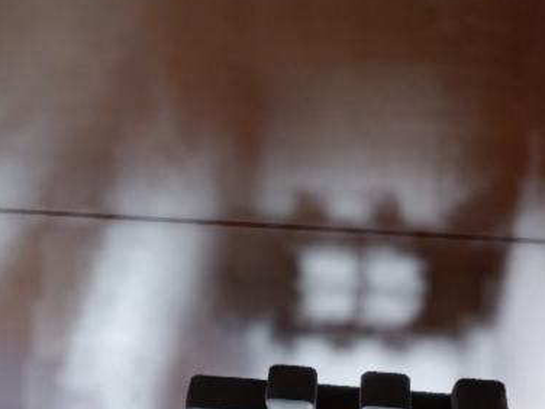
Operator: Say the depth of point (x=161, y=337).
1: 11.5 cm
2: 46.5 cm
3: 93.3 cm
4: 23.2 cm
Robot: 1
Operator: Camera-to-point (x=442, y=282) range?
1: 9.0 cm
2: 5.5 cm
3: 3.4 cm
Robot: 1
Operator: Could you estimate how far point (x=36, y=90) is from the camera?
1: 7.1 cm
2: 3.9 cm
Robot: 1
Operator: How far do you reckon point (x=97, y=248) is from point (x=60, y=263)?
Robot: 0.9 cm
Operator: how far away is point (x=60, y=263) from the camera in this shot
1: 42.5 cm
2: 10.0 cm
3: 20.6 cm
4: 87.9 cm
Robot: 2
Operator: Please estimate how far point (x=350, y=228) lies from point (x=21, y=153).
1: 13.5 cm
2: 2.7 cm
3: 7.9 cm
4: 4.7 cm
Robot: 4
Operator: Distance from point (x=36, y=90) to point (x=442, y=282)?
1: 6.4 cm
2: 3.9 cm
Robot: 1
